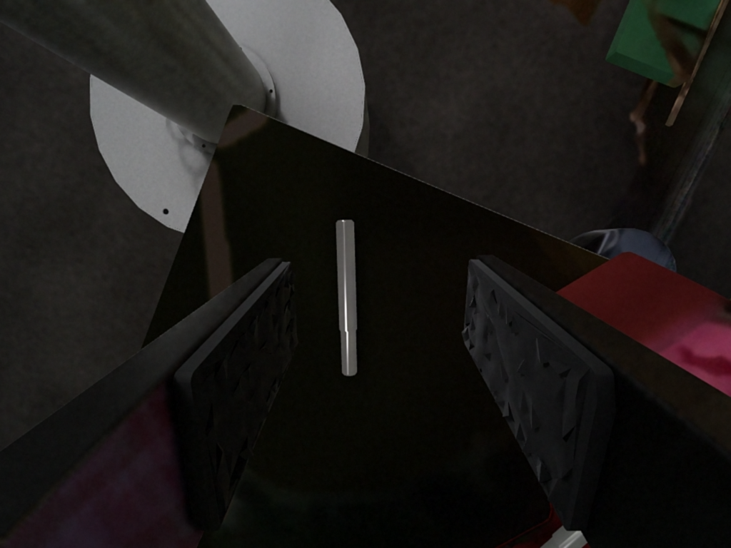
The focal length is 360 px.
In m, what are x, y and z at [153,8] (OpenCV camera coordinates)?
(-0.200, -0.251, 0.341)

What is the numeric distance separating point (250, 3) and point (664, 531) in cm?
81.9

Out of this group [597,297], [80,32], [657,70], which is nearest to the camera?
[597,297]

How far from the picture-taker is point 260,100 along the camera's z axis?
0.618 meters

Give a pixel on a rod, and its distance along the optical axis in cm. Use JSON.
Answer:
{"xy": [344, 264], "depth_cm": 19.0}

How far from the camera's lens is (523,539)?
20.7 centimetres

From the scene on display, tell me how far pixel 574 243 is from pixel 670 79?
354 millimetres

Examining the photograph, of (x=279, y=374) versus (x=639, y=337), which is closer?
(x=279, y=374)

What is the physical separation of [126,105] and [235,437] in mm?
815

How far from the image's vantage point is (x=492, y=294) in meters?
0.068

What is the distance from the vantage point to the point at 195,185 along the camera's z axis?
670 millimetres

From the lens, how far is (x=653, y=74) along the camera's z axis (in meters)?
0.691

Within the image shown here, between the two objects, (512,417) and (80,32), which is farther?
(80,32)

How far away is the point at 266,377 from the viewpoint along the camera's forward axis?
0.065 m

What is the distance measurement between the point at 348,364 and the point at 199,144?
610 mm

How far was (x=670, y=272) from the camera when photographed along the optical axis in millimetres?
190

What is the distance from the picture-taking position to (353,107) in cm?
64.5

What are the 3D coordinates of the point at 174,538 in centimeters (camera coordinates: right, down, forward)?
(-2.1, 2.8, 3.9)
